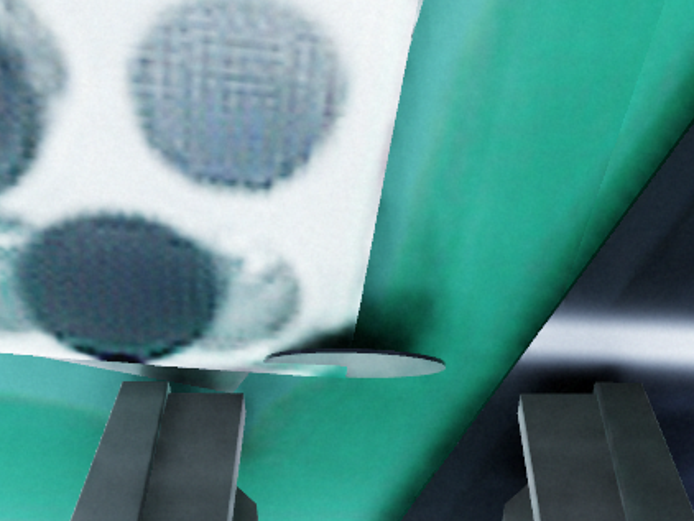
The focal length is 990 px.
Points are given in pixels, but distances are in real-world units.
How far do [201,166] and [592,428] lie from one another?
0.045 m

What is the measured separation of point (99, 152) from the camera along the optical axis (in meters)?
0.080

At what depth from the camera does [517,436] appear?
108mm

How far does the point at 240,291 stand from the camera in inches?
3.51

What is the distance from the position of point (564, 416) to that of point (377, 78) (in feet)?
0.131

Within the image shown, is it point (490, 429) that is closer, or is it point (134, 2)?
point (134, 2)

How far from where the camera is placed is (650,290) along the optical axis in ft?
0.308

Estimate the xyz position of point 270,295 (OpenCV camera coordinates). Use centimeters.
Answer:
(-0.7, 0.3, 9.0)

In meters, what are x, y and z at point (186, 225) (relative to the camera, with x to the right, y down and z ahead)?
(-0.014, -0.003, 0.084)

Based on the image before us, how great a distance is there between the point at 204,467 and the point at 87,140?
0.106ft

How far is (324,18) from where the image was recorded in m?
0.073

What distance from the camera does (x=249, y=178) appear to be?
82 mm

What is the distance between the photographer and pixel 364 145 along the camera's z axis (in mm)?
80

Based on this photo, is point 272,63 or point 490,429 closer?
point 272,63

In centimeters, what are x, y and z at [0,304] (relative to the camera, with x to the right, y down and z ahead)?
(-3.1, 0.4, 9.0)

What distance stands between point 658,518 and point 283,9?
5.3 cm

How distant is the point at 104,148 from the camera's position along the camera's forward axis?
3.13 inches

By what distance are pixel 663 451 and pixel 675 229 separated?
21 millimetres

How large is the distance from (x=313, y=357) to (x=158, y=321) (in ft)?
0.048

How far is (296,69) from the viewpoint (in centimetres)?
7.6
